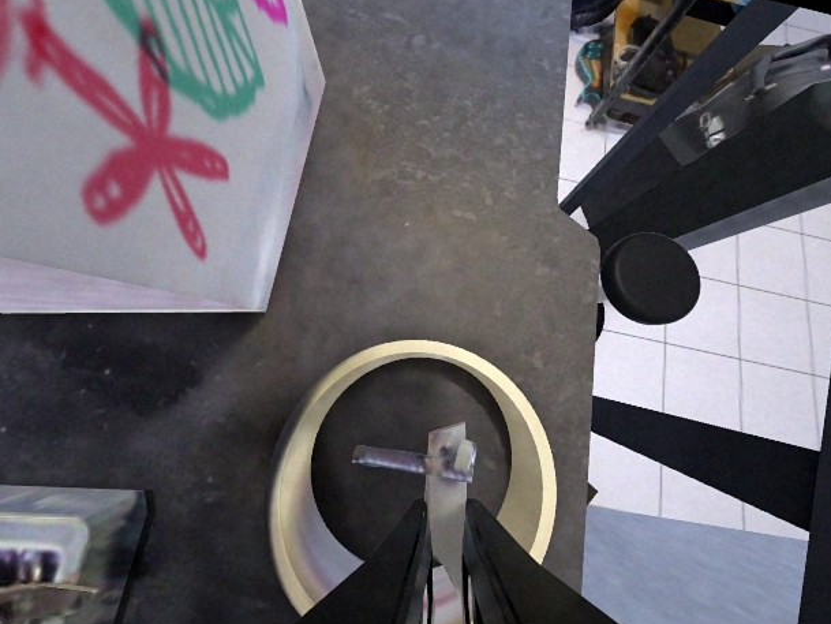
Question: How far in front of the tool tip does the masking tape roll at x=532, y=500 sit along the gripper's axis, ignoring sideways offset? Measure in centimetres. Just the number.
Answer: 2.0

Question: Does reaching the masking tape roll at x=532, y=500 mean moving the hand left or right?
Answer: right

